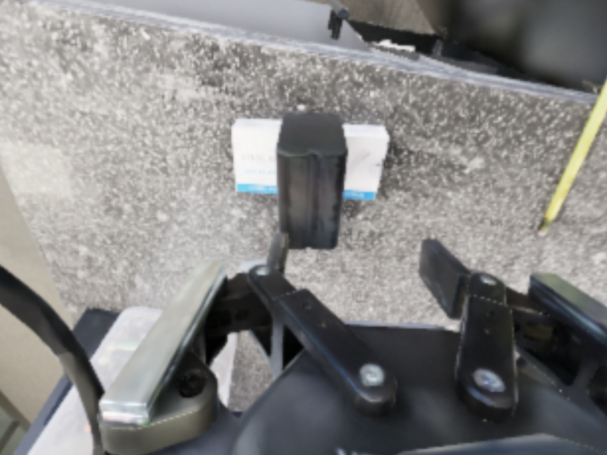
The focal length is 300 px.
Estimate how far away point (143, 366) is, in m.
0.07
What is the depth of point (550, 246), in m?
0.29
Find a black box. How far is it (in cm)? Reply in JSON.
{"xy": [309, 171], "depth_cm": 16.3}
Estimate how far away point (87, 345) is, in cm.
34.8
